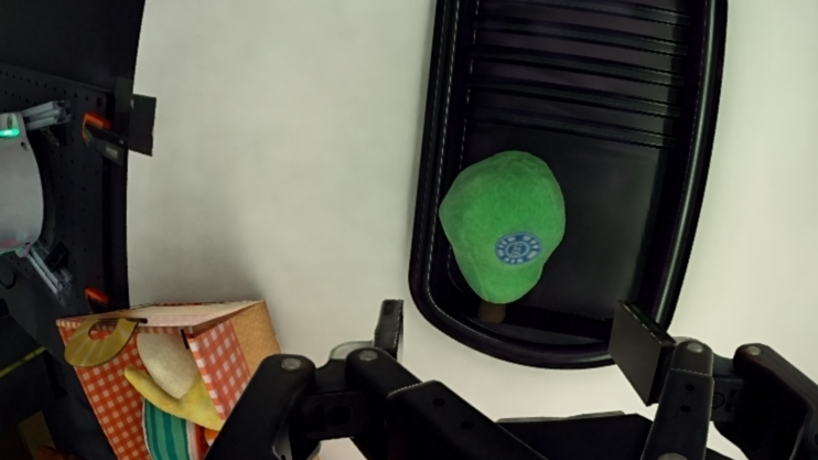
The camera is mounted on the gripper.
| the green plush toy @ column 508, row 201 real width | 5.8 centimetres |
